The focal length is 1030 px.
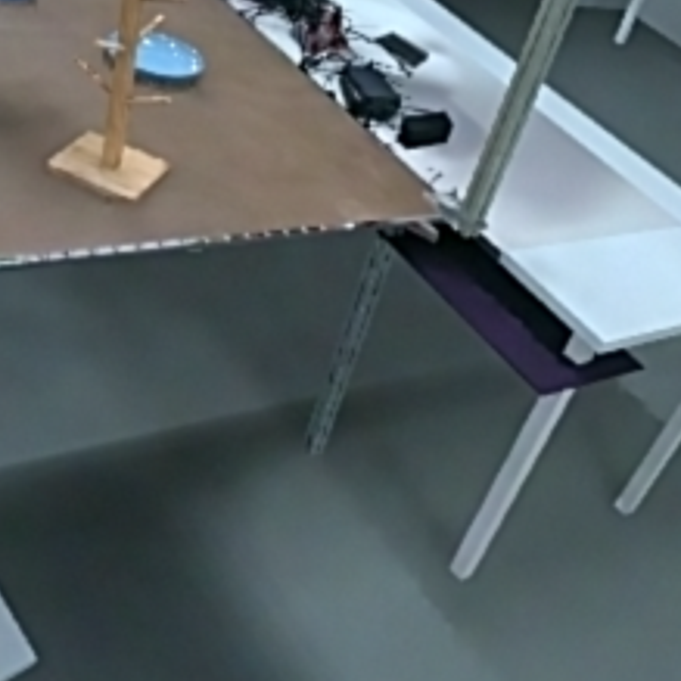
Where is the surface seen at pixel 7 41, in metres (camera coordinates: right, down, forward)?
(-0.651, -0.576, 2.110)

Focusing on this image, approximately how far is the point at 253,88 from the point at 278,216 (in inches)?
20.23

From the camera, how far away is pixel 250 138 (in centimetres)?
208.1

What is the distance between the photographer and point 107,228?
5.518 ft

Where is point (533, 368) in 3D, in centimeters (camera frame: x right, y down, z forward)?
(35.9, 5.6, 191.7)

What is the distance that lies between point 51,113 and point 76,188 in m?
0.252

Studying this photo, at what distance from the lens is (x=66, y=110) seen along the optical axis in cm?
195.7

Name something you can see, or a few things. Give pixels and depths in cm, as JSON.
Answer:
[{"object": "light wooden mug rack", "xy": [110, 163], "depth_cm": 180.2}]

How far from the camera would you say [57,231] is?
163.5cm

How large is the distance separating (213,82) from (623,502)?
4.841 feet

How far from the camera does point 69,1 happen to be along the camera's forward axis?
2355mm

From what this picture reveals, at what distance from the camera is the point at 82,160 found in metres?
1.804

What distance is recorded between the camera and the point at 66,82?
2.046 meters

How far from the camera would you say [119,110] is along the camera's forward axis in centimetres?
174.6

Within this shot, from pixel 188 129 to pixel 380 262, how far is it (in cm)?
47.6
